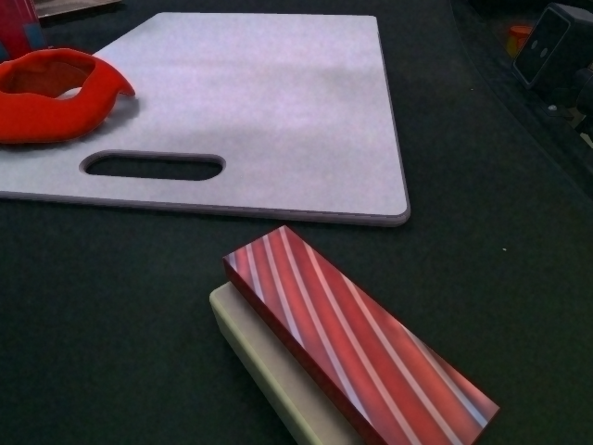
[request] From the camera, how far is pixel 424,185?
[reply] 18.1 centimetres
[request] For this image, determine the depth of the white cutting board @ 315,122.
[reply] 21.9 centimetres
[request] does the orange curved toy @ 29,78 exceed 40 centimetres in distance from the camera
Answer yes or no.
[reply] no
